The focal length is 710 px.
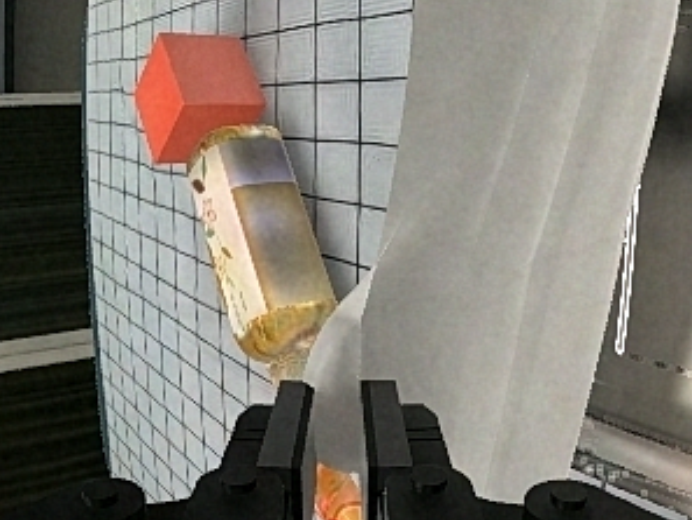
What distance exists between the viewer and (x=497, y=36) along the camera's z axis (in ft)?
0.42

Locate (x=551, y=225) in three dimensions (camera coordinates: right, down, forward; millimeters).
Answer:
(55, -9, 186)

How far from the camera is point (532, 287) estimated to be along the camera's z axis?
192 millimetres

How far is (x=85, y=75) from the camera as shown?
2.835ft

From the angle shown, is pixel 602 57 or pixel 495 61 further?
pixel 602 57

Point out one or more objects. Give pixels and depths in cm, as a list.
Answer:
- yellow drink bottle (241, 166): 45.2 cm
- orange cube box (175, 94): 47.3 cm
- white sheet (481, 250): 16.0 cm

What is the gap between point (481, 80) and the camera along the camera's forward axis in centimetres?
13.0

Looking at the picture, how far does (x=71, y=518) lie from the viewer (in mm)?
82

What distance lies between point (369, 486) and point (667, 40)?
166mm

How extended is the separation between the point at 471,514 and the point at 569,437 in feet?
0.58

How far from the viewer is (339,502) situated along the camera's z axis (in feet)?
1.24

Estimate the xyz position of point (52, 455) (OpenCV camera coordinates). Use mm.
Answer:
(-469, 318, 1050)

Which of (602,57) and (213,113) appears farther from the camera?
(213,113)

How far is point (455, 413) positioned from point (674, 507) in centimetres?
15.4

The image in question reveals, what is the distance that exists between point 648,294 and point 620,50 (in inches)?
5.56

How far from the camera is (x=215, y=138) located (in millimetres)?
456

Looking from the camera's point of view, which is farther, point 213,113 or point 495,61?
point 213,113

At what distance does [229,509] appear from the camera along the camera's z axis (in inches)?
3.43
